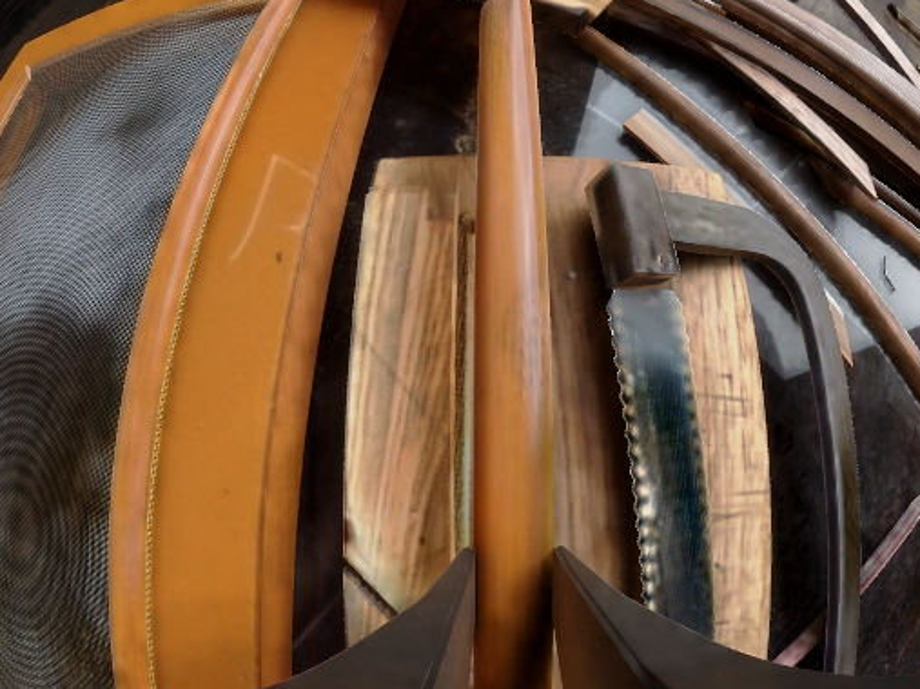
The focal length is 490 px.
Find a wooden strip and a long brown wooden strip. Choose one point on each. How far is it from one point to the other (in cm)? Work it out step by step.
Wooden strip: pixel (641, 126), depth ≈ 21.6 cm
Long brown wooden strip: pixel (510, 173), depth ≈ 12.7 cm
Gap across the image ≈ 9.7 cm
Depth gap = 21.6 − 12.7 = 8.9 cm
Distance = √(gap across the image² + depth gap²) = √(9.7² + 8.9²) = 13.2 cm
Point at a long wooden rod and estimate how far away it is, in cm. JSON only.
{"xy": [864, 292], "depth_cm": 20.1}
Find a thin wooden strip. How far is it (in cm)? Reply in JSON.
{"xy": [919, 80], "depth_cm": 24.4}
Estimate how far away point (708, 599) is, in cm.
13.7
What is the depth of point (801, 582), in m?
0.178
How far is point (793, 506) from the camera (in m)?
0.186
